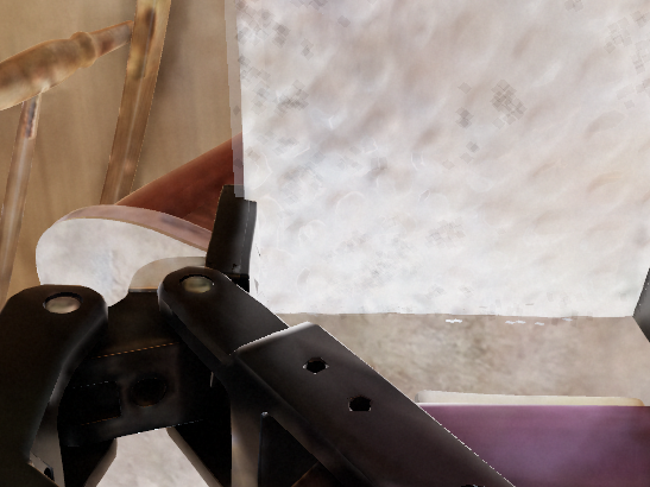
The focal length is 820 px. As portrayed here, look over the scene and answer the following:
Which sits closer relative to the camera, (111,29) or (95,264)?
(95,264)

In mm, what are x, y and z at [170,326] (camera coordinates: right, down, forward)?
(-23, 12, 120)

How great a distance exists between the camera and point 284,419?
0.094 meters

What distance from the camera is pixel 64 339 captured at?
0.347ft

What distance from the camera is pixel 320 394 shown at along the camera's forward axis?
0.301 ft

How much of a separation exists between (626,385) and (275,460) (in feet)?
0.721

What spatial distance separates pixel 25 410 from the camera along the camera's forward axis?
0.093m

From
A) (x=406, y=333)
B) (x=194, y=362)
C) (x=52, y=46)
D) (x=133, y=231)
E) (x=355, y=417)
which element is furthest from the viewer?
(x=52, y=46)

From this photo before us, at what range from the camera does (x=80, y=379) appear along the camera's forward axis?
113 mm

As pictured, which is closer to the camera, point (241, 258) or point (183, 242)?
point (241, 258)

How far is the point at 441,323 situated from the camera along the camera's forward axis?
305 mm

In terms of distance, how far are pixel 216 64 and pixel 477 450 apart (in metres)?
0.833

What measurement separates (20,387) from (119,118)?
2.661 ft

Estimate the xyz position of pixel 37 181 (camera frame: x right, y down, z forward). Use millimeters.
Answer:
(-357, -78, 1011)

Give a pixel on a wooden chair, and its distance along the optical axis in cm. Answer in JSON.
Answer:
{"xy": [38, 68], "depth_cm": 71.1}

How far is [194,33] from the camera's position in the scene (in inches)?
34.73

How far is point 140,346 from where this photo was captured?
11.5 cm
